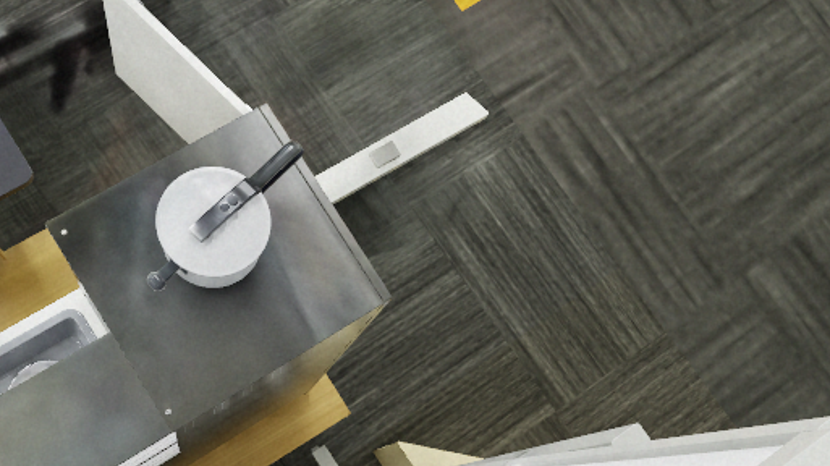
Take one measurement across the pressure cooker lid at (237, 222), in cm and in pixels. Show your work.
Physical span ~ 11.5 cm
Edges: (222, 168), (250, 264)
Apparent span = sqrt((250 - 222)**2 + (264 - 168)**2) = 100 px
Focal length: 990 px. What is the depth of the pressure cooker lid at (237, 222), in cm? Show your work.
Distance from the camera = focal length * physical span / apparent span = 990 * 11.5 / 100 = 113.8 cm
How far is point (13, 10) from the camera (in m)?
2.43
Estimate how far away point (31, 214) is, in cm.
234.0
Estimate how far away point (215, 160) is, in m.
1.21
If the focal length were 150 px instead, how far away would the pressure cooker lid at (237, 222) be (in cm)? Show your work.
Distance from the camera = focal length * physical span / apparent span = 150 * 11.5 / 100 = 17.2 cm
